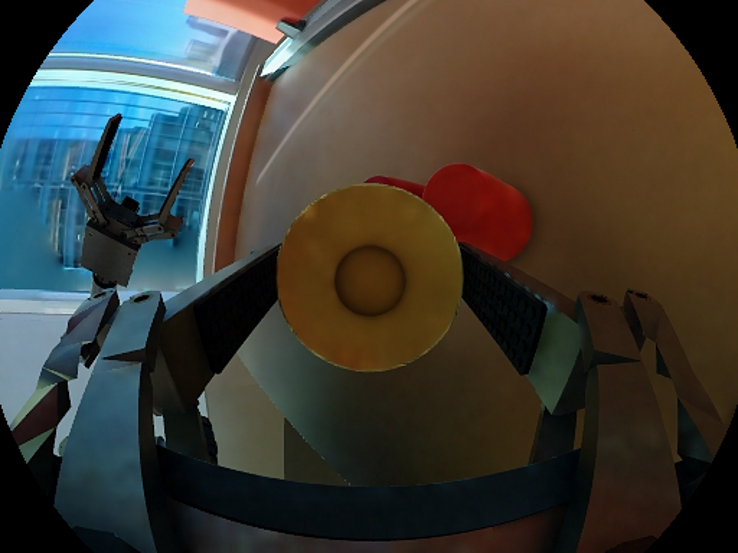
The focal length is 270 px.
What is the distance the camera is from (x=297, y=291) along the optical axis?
0.124 meters

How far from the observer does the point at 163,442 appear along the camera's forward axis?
1.135 feet

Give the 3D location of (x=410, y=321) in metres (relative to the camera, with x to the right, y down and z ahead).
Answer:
(0.022, 0.025, 0.143)

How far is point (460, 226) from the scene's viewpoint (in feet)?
0.543

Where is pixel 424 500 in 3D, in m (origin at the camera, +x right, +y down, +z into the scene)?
(0.004, 0.018, 0.016)

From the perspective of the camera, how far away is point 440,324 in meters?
0.110

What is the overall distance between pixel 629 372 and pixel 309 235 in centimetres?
12.3

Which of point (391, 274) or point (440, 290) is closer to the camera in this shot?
point (440, 290)

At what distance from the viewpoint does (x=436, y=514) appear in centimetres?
1.5

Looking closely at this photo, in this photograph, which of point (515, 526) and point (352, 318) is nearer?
point (515, 526)

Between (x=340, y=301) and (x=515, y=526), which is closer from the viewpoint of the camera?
(x=515, y=526)

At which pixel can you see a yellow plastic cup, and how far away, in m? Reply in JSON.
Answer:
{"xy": [336, 259], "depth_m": 0.180}

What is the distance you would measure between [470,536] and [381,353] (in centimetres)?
10.8

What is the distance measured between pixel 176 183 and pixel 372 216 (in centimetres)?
21.8

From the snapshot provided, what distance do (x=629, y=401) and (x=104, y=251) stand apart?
15.99 inches

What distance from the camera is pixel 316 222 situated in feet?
0.394

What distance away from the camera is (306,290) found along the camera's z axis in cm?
13.5

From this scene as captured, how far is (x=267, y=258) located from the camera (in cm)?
9.8
